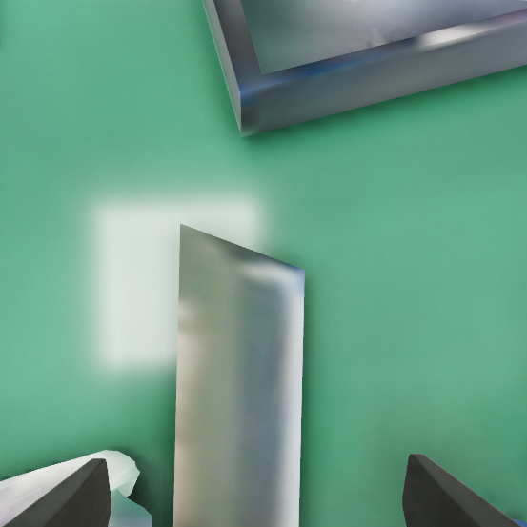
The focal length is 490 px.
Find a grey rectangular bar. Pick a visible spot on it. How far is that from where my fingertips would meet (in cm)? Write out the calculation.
Where the fingertips would meet: pixel (256, 480), depth ≈ 10.6 cm
Grey rectangular bar: pixel (220, 446), depth ≈ 14.6 cm
Forward = object depth − fingertip depth = 14.6 − 10.6 = 4.0 cm
Right of the fingertips ≈ -1.1 cm
Down from the fingertips ≈ 0.7 cm
Straight-line distance = √(forward² + right² + down²) = √(4.0² + (-1.1)² + 0.7²) = 4.2 cm
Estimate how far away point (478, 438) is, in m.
0.164
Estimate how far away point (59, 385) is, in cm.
16.1
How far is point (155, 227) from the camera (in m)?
0.164
